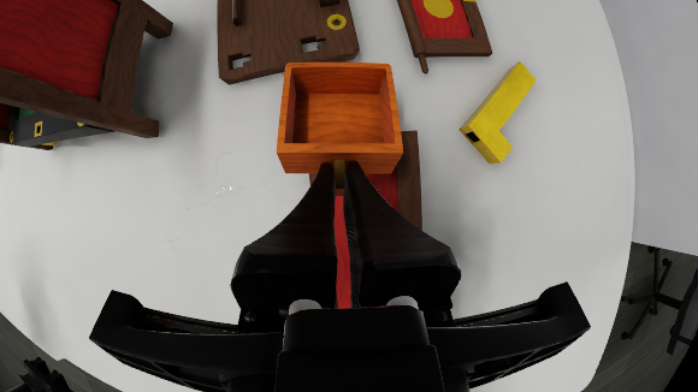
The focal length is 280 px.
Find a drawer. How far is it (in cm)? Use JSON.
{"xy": [330, 95], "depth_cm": 15.1}
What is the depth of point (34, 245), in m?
0.21
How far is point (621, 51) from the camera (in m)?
0.17
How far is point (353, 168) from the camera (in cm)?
11.1
